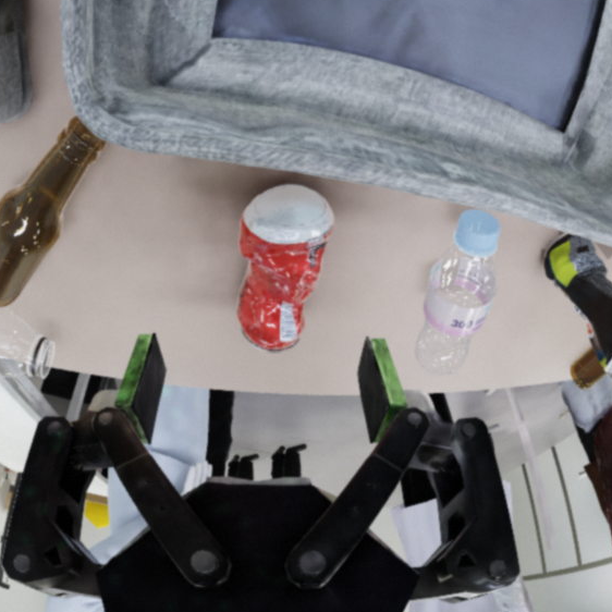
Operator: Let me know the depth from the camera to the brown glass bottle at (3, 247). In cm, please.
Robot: About 17.5 centimeters.
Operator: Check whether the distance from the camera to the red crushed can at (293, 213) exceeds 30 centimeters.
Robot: No.
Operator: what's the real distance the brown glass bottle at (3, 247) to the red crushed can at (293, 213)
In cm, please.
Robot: About 18.9 centimeters.
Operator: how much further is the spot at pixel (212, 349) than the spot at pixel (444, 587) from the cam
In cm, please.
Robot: About 28.6 centimeters.
